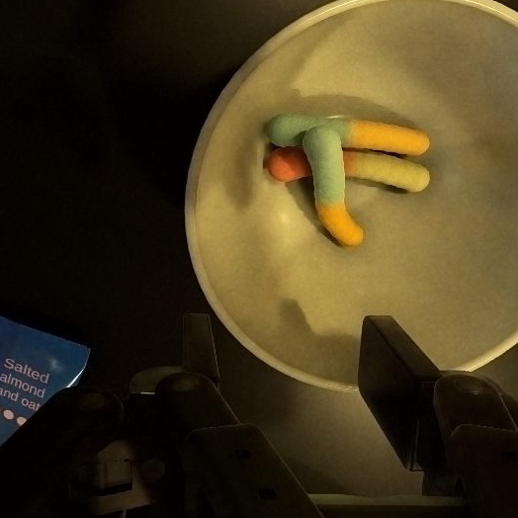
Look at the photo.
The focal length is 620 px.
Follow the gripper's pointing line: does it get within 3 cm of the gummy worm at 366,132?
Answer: No.
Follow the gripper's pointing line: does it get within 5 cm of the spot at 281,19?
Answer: No.
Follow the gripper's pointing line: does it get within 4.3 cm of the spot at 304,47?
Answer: No.
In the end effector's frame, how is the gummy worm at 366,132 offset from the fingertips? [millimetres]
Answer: Right by 32 mm, then up by 52 mm, then forward by 50 mm.
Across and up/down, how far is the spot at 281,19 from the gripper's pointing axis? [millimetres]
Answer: Right by 8 mm, then up by 88 mm.
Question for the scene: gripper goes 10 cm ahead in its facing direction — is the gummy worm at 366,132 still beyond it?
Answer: No.
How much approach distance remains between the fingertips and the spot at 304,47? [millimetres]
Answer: 37 mm.
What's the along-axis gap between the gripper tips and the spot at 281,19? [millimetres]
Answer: 77 mm.
